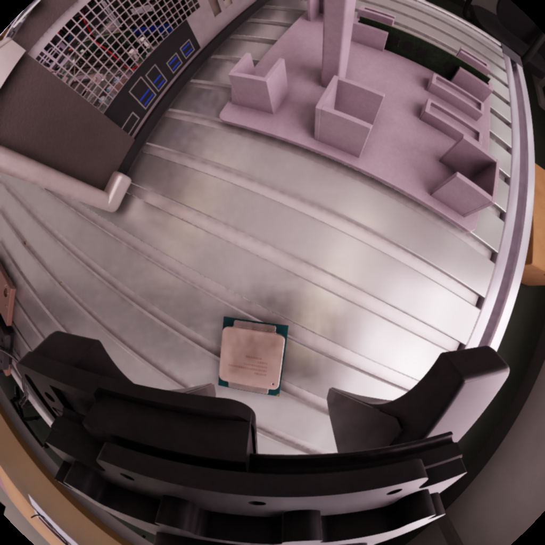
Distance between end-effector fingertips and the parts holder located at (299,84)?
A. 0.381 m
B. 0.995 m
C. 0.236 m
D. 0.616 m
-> C. 0.236 m
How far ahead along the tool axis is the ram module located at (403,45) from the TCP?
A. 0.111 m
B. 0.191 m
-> A. 0.111 m
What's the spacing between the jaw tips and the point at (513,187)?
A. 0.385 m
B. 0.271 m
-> B. 0.271 m
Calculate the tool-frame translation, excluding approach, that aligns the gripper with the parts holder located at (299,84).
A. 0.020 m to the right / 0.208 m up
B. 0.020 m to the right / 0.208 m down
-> A. 0.020 m to the right / 0.208 m up
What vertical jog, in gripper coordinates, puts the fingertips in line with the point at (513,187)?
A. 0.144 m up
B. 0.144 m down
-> A. 0.144 m up
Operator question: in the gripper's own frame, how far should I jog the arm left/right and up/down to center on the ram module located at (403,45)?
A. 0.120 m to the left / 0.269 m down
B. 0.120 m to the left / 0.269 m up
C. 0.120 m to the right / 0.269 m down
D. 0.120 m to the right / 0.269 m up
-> D. 0.120 m to the right / 0.269 m up
